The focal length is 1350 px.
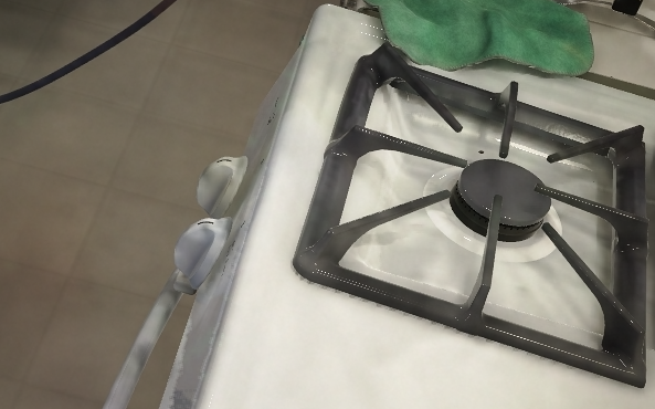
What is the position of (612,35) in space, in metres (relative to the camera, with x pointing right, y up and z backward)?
(0.240, 0.142, -1.140)

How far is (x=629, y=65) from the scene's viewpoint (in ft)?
3.638

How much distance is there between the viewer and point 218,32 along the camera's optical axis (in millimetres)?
2674

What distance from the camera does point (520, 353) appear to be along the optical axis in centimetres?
83.2

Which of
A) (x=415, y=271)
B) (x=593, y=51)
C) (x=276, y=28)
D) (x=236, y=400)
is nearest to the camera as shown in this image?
(x=236, y=400)

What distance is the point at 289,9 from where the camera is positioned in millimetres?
2798

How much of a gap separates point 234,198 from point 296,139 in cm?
9.5

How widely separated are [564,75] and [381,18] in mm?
154

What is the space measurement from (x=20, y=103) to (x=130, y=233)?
36.9 cm

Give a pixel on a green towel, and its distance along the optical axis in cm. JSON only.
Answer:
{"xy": [464, 3], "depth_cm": 108.8}

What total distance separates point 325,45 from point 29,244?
46.83 inches

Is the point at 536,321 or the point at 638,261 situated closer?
the point at 536,321

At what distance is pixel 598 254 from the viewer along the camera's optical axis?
3.178 ft

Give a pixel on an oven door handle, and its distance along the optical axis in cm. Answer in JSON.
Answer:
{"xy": [133, 368], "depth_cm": 94.0}

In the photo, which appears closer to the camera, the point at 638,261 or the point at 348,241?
the point at 348,241

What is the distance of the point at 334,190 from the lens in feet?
2.930

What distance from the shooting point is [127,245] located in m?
2.155

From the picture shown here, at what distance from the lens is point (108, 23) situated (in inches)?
102.92

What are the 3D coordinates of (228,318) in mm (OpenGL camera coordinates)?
(-58, -67, -787)

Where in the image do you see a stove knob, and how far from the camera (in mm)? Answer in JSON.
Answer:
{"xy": [223, 188], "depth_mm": 977}
